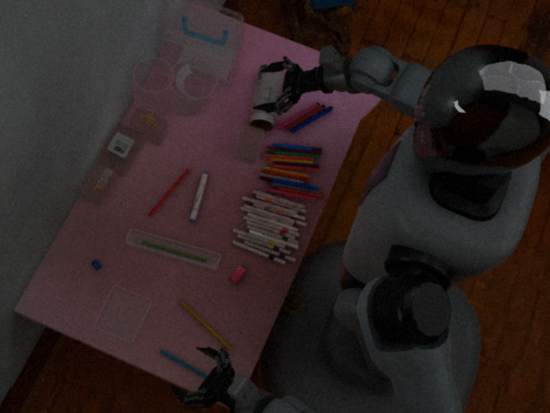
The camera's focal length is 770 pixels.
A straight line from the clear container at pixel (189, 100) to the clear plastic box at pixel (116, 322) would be 55 centimetres long.
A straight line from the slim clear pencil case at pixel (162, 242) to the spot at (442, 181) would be 88 centimetres long.
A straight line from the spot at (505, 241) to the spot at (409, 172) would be 17 centimetres long.
